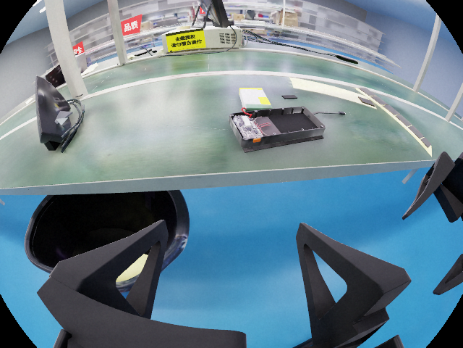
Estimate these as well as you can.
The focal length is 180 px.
remaining end effector advance to the open rectangular housing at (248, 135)?
[a] 193 mm
[b] 20 mm
[c] 90 mm
[d] 43 mm
a

Is the fingertip distance to the spot at (342, 150) shorter than 100 mm?
[a] Yes
[b] No
b

Is the white battery pack still farther away than 410 mm along the line the tool tip is pointing?
[a] Yes
[b] No
b

need to line up on the open rectangular housing, how much each way
[a] right by 24 mm, then up by 21 mm
[b] left by 24 mm, then down by 21 mm
[c] left by 24 mm, then up by 21 mm
[d] right by 24 mm, then down by 21 mm
a

What's the image-vertical offset of the white battery pack from the gripper's line in the wrist camera?
[a] up by 74 mm
[b] down by 74 mm
a

Is the target, the white battery pack, left or right of where the fingers are?
[a] left
[b] right
b

Estimate the sideways and vertical offset of the spot at (352, 147) from the gripper's line of sight.
[a] right by 239 mm, then up by 5 mm
[b] left by 239 mm, then up by 5 mm
a

For alignment with the spot at (85, 174), would you move the gripper left or right?
[a] right
[b] left
b

